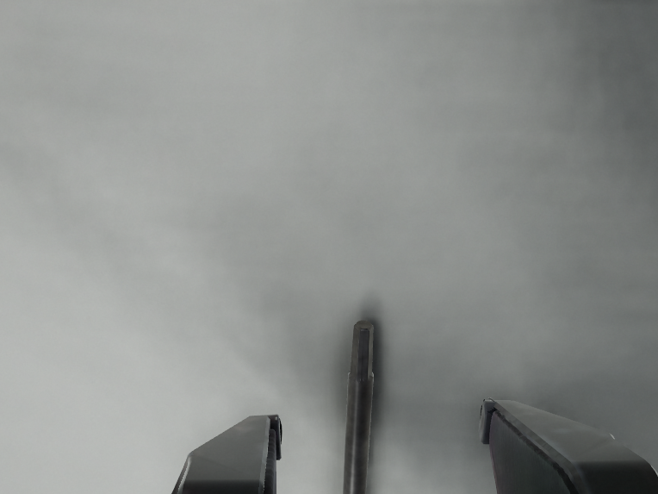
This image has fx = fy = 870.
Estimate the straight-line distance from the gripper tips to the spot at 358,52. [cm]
4.3 centimetres
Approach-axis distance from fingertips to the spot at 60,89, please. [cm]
1.3 centimetres
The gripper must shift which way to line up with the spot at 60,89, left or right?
Left
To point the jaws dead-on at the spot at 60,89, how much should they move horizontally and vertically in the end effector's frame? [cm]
Left: 3.6 centimetres and up: 3.7 centimetres
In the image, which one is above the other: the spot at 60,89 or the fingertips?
The spot at 60,89
